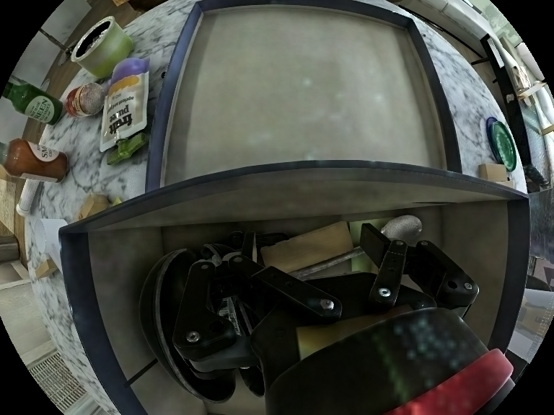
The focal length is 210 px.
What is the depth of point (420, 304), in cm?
6.6
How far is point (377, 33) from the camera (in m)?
0.19
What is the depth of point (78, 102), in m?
0.14
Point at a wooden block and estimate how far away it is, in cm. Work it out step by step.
Location: (288, 251)
Endpoints: (264, 263), (350, 235)
Apparent size = sqrt((350 - 264)^2 + (263 - 235)^2) = 90 px
Actual size: about 7.6 cm
Depth = focal length * actual size / apparent size = 210 * 7.6 / 90 = 17.7 cm
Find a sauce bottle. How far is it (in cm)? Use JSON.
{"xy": [54, 166], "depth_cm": 15.7}
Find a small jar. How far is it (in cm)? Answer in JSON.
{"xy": [93, 93], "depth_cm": 16.0}
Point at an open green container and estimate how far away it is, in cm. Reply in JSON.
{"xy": [110, 51], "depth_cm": 15.5}
